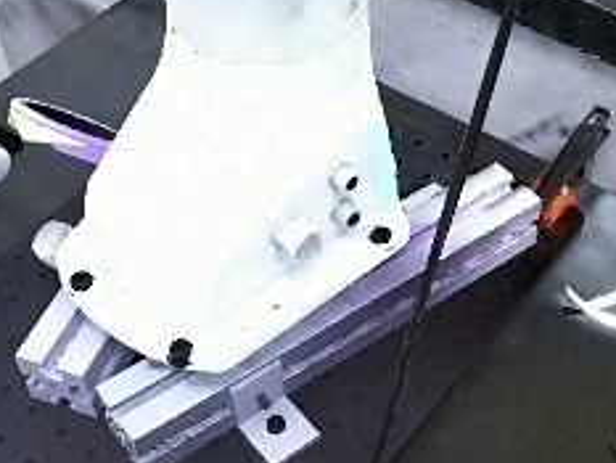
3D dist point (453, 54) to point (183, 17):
36 cm
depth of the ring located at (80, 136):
70 cm
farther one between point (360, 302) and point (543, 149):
point (543, 149)
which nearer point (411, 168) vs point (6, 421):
point (6, 421)
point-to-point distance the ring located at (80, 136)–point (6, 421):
18 cm
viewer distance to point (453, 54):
88 cm
